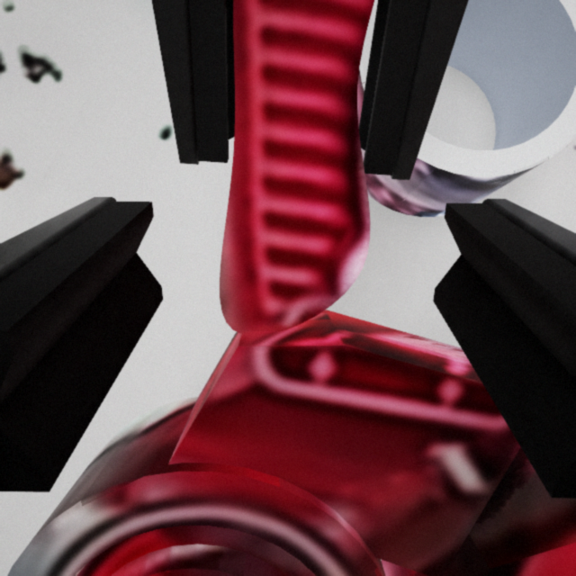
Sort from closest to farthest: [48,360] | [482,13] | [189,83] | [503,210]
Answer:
[48,360]
[503,210]
[189,83]
[482,13]

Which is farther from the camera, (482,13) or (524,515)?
(482,13)

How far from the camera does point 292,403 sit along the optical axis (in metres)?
0.116

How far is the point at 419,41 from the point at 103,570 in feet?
0.471

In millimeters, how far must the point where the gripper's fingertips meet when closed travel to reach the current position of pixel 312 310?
26

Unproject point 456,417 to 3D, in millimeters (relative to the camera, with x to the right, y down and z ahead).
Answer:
(40, 31, 117)

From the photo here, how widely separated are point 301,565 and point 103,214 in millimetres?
95

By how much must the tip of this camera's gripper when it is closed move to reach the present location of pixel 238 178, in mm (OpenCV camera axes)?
(-15, -18, 16)

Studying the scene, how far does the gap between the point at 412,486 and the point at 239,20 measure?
121mm

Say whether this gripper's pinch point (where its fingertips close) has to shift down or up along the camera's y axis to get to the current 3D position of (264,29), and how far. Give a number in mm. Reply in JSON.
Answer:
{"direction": "up", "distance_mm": 53}

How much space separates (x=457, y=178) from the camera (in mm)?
192

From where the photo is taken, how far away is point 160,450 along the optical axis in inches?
4.93

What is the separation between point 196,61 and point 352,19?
3.9 cm

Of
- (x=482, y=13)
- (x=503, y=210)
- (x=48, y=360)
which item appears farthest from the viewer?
(x=482, y=13)

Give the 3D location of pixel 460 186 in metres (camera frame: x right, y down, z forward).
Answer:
(0.071, -0.042, 0.201)

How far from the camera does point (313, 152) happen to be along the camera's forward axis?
0.122m

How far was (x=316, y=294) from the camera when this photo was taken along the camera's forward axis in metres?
0.127

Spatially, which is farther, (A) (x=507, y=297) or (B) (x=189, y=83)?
(B) (x=189, y=83)

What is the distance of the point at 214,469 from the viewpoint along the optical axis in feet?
0.375

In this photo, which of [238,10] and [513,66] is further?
[513,66]

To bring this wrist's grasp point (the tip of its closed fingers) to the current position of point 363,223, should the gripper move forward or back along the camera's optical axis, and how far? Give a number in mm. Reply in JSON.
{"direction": "forward", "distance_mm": 18}

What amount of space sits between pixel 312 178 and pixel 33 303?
82 millimetres

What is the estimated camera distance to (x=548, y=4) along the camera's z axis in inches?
7.72

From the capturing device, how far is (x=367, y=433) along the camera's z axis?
4.61 inches

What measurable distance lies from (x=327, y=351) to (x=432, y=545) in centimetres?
5.7

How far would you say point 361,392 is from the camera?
116 mm

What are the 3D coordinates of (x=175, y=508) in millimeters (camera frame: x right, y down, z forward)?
(-26, 51, 113)
